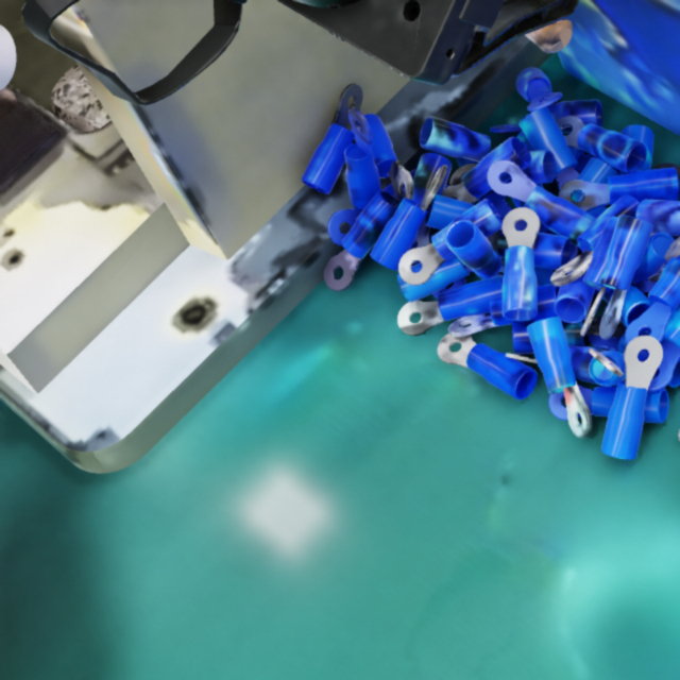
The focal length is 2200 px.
How much distance separates the camera from the blue connector seen at (327,150), in cm? Leave out the unit.

83.4

The spot at (481,672): less than 33 centimeters from camera?

no

how far is it the spot at (481,672) to the blue connector seen at (327,150)
In cm, please. Leave out the unit.

21.6

Please estimate how far the spot at (193,390) lies from the spot at (426,313). In cm, please. Leave out the unit.

9.2

What distance separates the spot at (60,430) from the camera, in cm? Leave out the unit.

82.2

